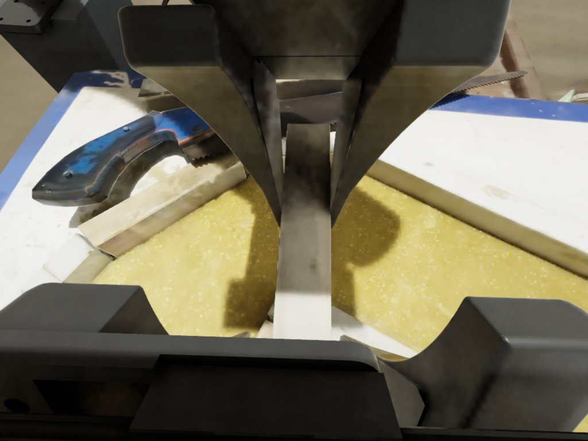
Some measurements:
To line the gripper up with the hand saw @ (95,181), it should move 15.9 centimeters left and 5.9 centimeters up.
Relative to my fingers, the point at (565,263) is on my right.
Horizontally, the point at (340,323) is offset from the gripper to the right.
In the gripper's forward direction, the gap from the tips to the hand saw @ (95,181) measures 9.7 centimeters.
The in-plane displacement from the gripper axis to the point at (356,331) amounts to 4.0 centimeters right and 2.0 centimeters down.
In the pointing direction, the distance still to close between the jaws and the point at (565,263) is 7.8 centimeters.
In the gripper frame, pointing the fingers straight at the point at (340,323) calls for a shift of 3.0 centimeters right and 1.7 centimeters down.
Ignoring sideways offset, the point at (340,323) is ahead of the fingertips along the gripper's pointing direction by 2.8 centimeters.
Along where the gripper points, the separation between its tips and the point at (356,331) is 2.4 centimeters.
